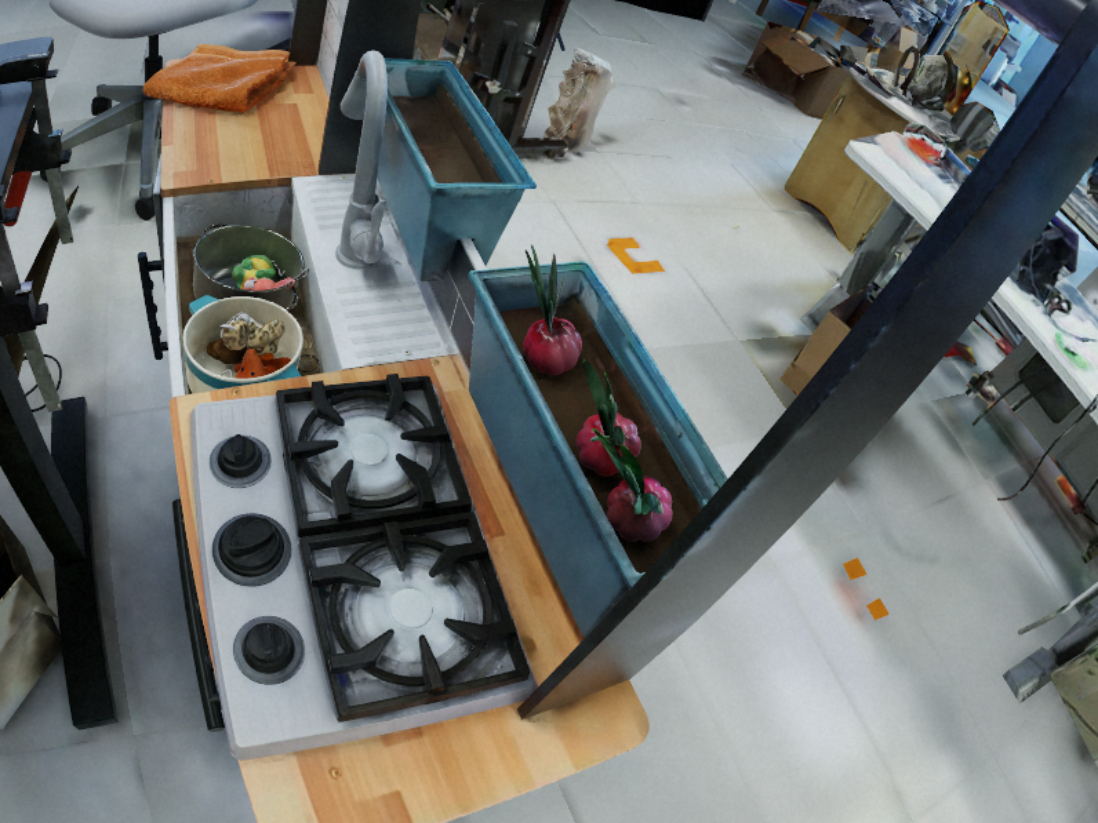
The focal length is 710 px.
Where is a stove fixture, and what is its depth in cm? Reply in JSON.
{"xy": [304, 448], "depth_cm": 51.7}
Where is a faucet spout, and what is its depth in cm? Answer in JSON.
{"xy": [362, 105], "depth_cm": 65.7}
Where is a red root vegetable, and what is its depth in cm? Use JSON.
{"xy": [545, 339], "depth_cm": 48.0}
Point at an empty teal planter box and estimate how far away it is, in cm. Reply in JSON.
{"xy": [472, 171], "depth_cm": 66.1}
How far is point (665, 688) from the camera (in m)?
1.141
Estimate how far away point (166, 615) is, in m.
0.948
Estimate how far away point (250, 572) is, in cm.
45.7
